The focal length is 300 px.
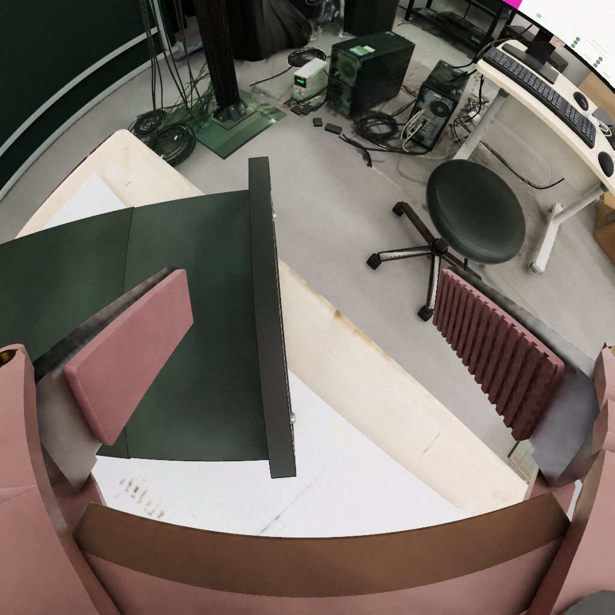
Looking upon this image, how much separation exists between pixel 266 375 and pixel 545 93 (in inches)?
41.76

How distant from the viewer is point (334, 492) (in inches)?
12.31

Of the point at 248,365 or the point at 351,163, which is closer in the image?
the point at 248,365

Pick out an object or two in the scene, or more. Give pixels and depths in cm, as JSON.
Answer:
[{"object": "power supply", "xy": [305, 81], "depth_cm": 114.7}, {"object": "black keyboard", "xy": [506, 62], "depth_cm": 56.1}, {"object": "black stool", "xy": [463, 213], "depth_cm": 66.7}]

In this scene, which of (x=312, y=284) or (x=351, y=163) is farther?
(x=351, y=163)

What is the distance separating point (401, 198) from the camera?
3.766ft

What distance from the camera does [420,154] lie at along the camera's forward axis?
1154mm

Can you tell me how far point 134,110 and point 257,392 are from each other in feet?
5.933

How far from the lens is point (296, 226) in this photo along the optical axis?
3.601ft

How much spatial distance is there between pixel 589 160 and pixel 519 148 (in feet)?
3.342

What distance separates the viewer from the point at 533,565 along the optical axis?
0.042ft

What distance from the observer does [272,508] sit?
1.001 feet

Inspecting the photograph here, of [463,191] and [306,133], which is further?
[306,133]

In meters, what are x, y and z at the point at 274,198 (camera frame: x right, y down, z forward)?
(-0.130, -0.424, 1.122)

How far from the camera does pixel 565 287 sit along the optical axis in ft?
3.622

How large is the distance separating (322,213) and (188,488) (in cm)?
101.6

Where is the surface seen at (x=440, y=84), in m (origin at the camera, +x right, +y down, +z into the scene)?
(0.544, -0.910, 0.921)

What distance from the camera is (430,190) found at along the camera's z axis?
2.267 ft
